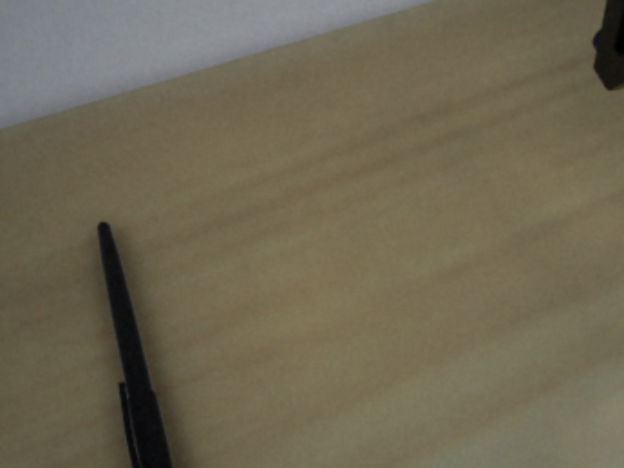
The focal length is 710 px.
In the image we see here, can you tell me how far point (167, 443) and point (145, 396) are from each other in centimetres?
1.9

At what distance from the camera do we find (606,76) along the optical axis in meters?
0.264

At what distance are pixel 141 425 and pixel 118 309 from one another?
5.2 cm

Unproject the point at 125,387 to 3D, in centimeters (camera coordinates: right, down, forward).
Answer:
(-6.6, 5.4, 25.7)

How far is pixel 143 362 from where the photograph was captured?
264mm

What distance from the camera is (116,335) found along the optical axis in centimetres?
27.2

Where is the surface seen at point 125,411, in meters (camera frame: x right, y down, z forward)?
(-0.064, 0.061, 0.249)

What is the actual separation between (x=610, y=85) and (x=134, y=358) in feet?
0.675

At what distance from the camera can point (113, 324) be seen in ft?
0.910

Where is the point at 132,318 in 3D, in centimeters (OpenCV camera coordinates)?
(-6.8, 3.2, 27.7)

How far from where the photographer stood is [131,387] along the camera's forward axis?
0.838 feet

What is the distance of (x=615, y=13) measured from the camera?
0.821 ft

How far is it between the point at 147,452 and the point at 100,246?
0.330 feet

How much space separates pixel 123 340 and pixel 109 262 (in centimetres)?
4.1

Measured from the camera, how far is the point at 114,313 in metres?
0.278

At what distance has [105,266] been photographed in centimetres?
29.5

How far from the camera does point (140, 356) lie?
264 mm
